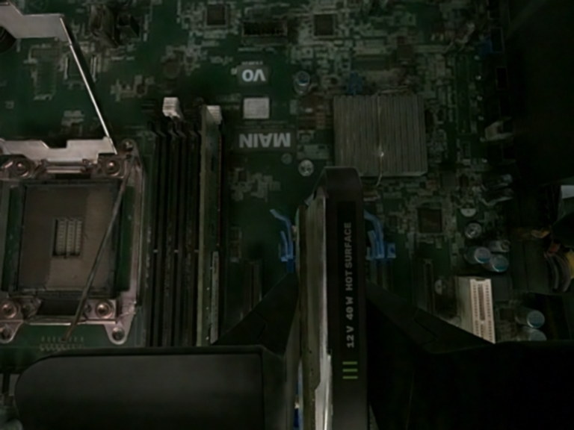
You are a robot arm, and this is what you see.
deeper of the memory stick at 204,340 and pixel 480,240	pixel 480,240
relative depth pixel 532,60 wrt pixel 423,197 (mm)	-34
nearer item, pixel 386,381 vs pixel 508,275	pixel 386,381
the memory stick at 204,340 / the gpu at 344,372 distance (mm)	69
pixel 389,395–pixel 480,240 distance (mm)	112
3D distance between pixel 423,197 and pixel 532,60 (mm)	68
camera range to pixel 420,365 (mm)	56
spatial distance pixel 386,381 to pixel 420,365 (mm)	18
